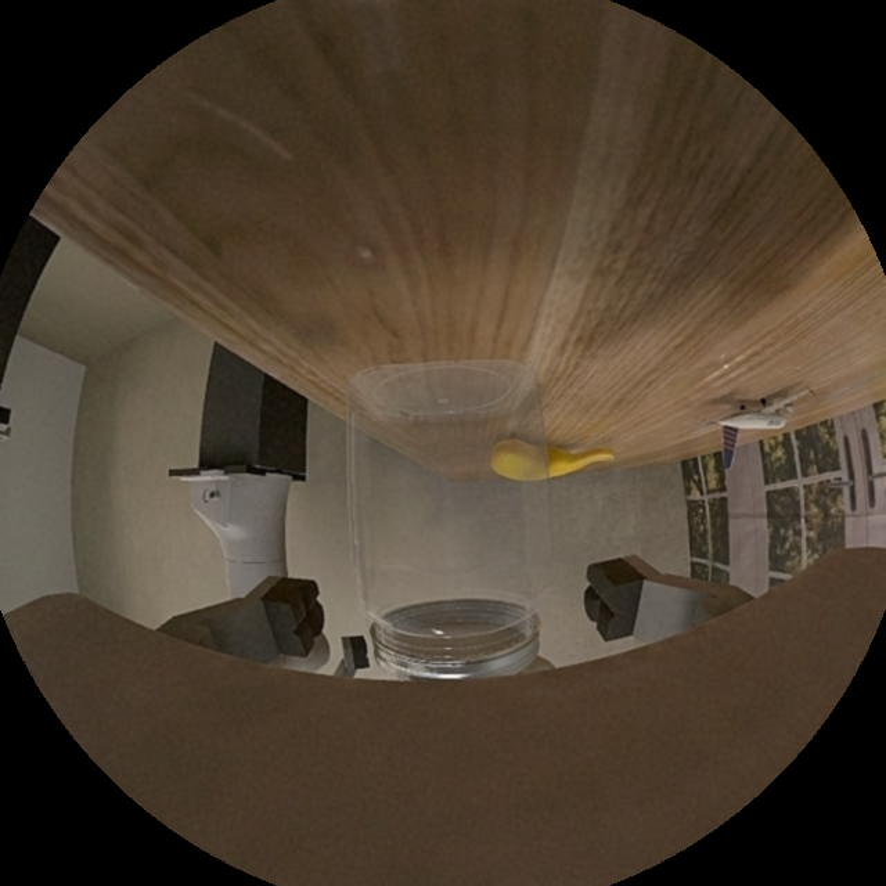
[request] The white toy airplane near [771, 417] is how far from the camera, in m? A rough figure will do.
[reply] roughly 0.18m
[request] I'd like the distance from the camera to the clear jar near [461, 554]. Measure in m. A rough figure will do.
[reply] roughly 0.11m
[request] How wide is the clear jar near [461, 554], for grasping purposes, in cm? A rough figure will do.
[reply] roughly 8cm
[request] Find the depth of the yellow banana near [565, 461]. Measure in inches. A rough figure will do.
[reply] roughly 14in
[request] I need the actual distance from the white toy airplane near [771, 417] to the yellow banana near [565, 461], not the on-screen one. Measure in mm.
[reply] roughly 230mm
